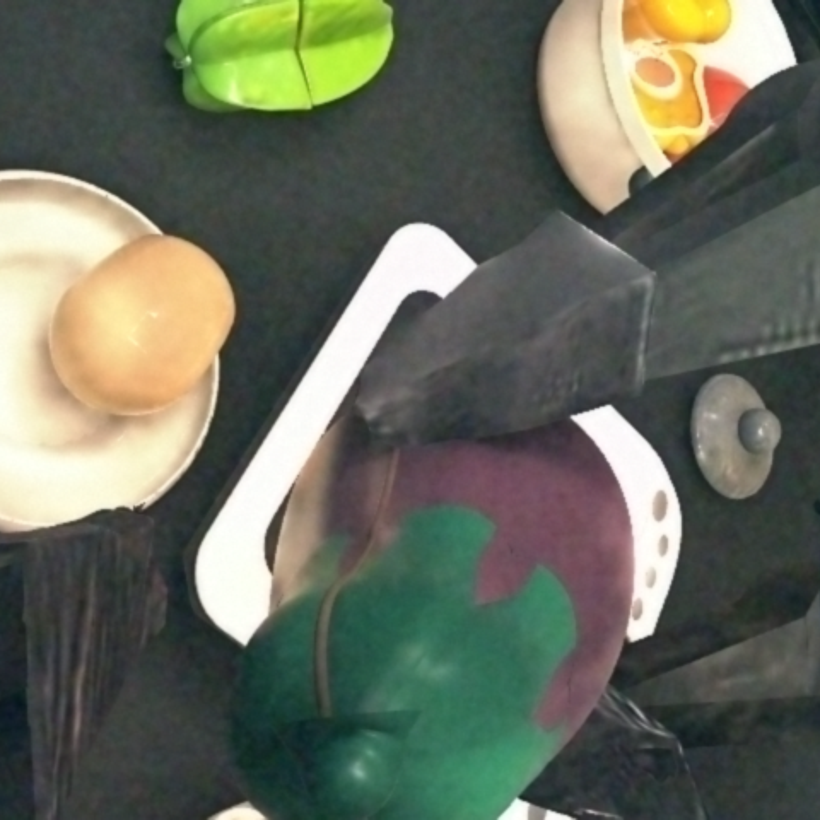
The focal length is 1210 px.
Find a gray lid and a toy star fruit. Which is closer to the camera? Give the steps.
Gray lid: at (735, 460), depth: about 53.3 cm
Toy star fruit: at (221, 62), depth: about 36.9 cm
Depths: 36.9 < 53.3
Answer: toy star fruit
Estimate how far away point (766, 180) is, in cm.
12.5
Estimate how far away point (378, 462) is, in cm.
12.4
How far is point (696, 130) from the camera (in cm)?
46.6
